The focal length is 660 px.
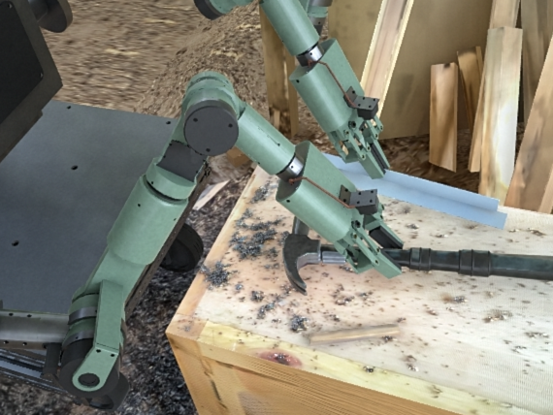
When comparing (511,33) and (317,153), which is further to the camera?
(511,33)

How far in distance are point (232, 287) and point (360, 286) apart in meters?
0.18

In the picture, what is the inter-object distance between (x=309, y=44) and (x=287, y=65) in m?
0.77

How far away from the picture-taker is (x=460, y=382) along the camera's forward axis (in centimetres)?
77.9

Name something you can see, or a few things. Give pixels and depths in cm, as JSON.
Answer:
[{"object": "pale wooden plank", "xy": [503, 55], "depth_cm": 140.7}, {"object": "big light-brown beam", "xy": [547, 161], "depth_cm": 112.6}, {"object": "short brown plank", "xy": [440, 79], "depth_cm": 161.3}, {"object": "wooden stick", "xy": [349, 336], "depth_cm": 83.0}, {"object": "long thin batten", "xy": [395, 2], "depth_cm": 136.4}]

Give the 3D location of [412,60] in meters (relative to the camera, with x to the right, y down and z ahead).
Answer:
(0.342, -0.368, 1.652)

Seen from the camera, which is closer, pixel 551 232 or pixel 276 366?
pixel 276 366

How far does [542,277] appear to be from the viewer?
0.84 metres

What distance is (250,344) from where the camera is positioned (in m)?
0.85

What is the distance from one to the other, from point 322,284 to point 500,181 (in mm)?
699

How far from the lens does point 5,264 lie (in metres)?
1.06

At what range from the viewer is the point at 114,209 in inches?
43.92

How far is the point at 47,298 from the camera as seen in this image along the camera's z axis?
99.9 cm

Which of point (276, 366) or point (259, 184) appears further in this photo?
point (259, 184)

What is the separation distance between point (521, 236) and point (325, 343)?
329mm

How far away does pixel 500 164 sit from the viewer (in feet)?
4.69

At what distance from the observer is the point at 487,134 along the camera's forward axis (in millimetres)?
1445

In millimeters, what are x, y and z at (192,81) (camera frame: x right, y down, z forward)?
(-93, -139, 728)
